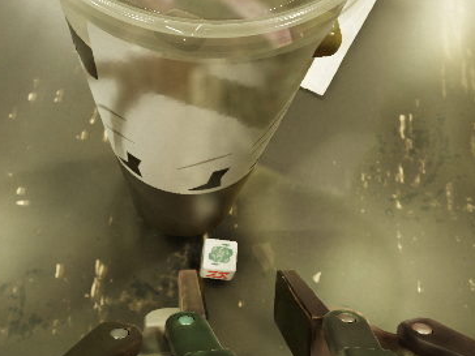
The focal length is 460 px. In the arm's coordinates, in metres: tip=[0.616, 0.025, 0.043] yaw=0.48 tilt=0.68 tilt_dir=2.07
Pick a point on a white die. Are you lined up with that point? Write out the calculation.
White die: at (213, 257)
Spot straight below the gripper: (217, 321)
Error right in the image ≈ -0.003 m
Error up in the image ≈ 0.027 m
Image right, in the arm's axes = (cos(yaw), sin(yaw)) = (cos(0.48), sin(0.48)) = (0.887, 0.462)
Image up, in the arm's axes = (-sin(yaw), cos(yaw)) = (-0.462, 0.887)
Move = error right · image right + error up · image up = -0.003 · (0.887, 0.462) + 0.027 · (-0.462, 0.887) = (-0.015, 0.023) m
Goal = tip + move = (0.616, 0.025) + (-0.015, 0.023) = (0.601, 0.048) m
Distance to move = √((-0.015)² + 0.023²) = 0.027 m
Lined up (within 0.02 m)? 0.027 ≥ 0.02, so no
